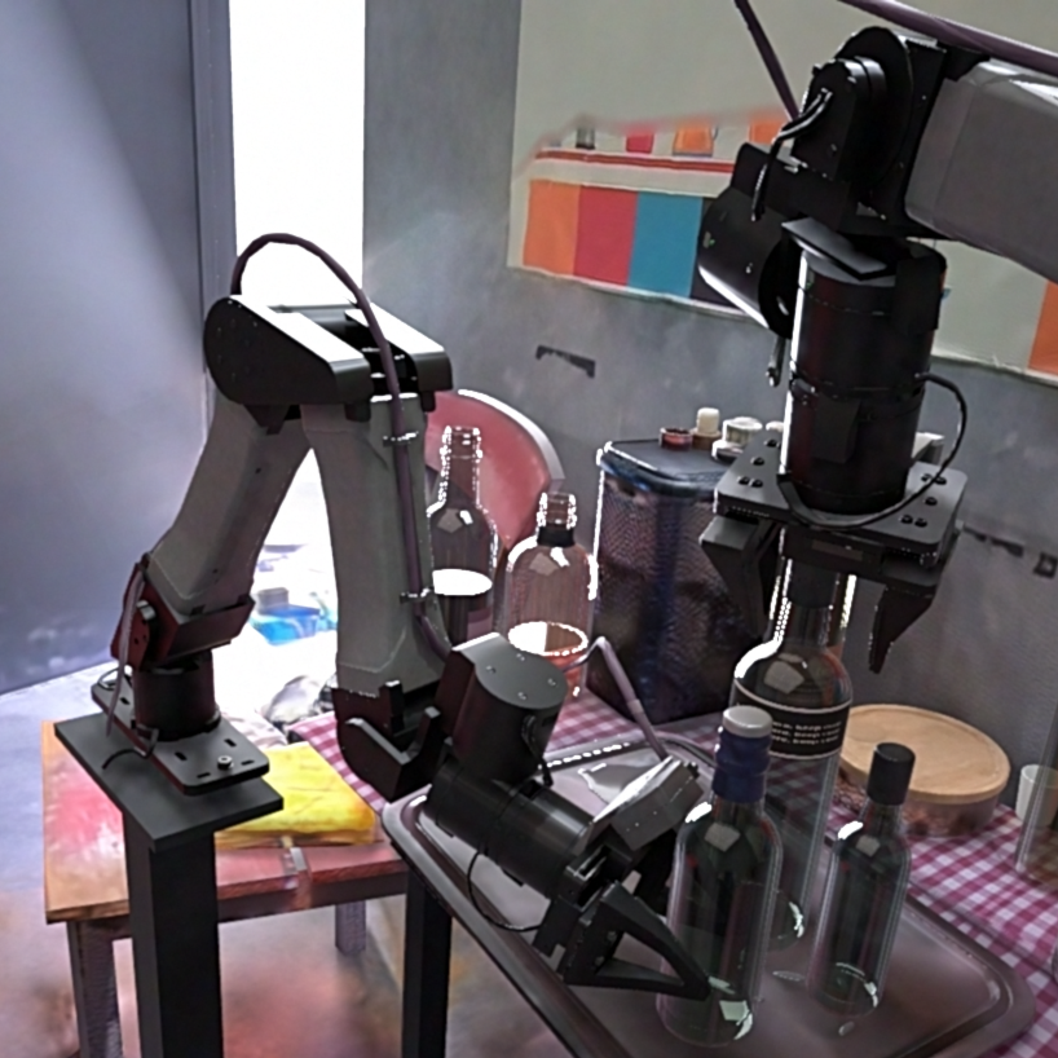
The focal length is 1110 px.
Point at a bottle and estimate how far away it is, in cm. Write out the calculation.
Pixel: (736, 908)
Edge pixels: (671, 878), (776, 895)
Apparent span = sqrt((776 - 671)^2 + (895 - 878)^2) = 106 px
Actual span: about 5.9 cm
Distance from the camera = focal length * actual span / apparent span = 1110 * 5.9 / 106 = 61.8 cm
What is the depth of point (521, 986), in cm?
69.6
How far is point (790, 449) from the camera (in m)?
0.49
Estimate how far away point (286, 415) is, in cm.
70.8
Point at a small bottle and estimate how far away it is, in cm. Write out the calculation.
Pixel: (884, 860)
Edge pixels: (821, 898), (899, 917)
Apparent span = sqrt((899 - 821)^2 + (917 - 898)^2) = 80 px
Actual span: about 4.8 cm
Distance from the camera = focal length * actual span / apparent span = 1110 * 4.8 / 80 = 66.6 cm
